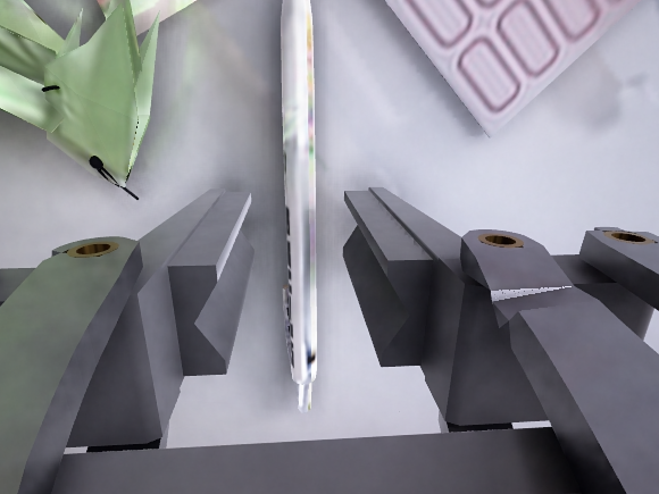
The point at (x=183, y=323) or the point at (x=430, y=16): which one is nearer the camera? Answer in a sentence.
Between the point at (x=183, y=323) and the point at (x=430, y=16), the one that comes first in depth is the point at (x=183, y=323).
What's the distance from my viewpoint to the white pen at (x=294, y=43)? Answer in centimetres. Answer in a sentence.
Along the camera's viewing axis, the white pen at (x=294, y=43) is 10.0 cm out.
Next: depth of the point at (x=140, y=18) minus depth of the point at (x=190, y=261). Answer in centimetres. Answer in a sentence.
Behind the point at (x=190, y=261), at a greater camera distance, sits the point at (x=140, y=18), by 4.0 cm.
Could you figure out which of the point at (x=300, y=198) and the point at (x=133, y=402) is farther away? Answer in a sentence.
Between the point at (x=300, y=198) and the point at (x=133, y=402), the greater distance from the camera belongs to the point at (x=300, y=198).
